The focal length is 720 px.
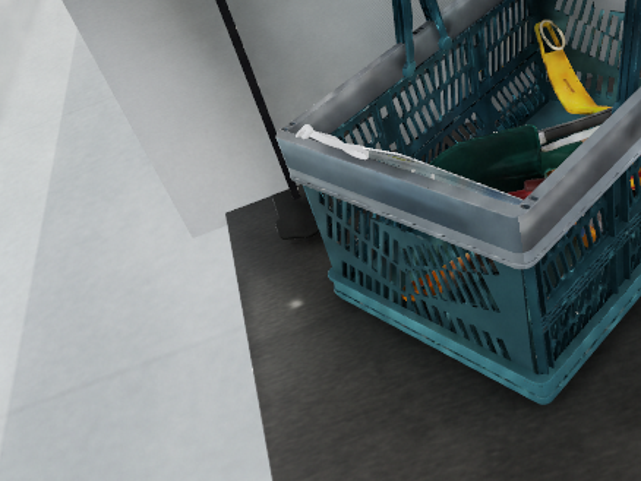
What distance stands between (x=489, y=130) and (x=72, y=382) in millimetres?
1559

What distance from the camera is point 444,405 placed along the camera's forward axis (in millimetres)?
467

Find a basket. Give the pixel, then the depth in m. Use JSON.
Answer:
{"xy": [533, 310], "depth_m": 0.401}

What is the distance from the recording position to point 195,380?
1758 mm

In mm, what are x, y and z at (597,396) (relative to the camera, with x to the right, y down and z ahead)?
(169, 95, 441)

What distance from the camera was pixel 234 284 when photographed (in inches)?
78.64

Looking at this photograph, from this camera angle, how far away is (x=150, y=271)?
216.0cm

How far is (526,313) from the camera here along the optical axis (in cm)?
40.5

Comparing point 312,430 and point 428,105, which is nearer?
point 312,430

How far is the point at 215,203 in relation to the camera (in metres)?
0.70

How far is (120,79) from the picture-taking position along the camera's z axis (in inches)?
24.07

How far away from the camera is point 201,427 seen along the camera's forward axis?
5.380ft

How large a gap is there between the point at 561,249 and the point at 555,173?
54 millimetres

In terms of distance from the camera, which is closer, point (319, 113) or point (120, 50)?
point (319, 113)

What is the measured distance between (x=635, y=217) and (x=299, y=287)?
26.5 cm

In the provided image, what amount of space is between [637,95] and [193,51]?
364 mm

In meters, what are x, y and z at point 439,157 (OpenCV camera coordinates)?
(0.092, -0.064, 0.553)

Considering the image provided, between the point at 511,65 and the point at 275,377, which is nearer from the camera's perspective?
the point at 275,377
